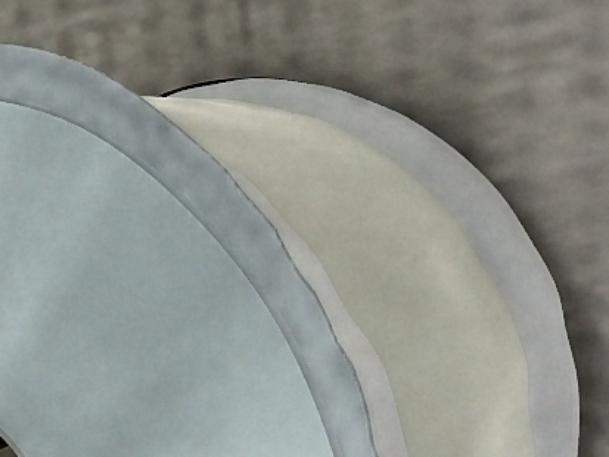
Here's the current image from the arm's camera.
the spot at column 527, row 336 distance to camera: 186 millimeters
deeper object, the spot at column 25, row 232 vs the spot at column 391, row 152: the spot at column 391, row 152
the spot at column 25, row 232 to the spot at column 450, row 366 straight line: 62 millimeters
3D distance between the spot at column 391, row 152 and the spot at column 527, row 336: 39 millimeters
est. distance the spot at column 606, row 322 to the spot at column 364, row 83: 65 millimeters
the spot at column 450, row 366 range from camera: 152 millimeters
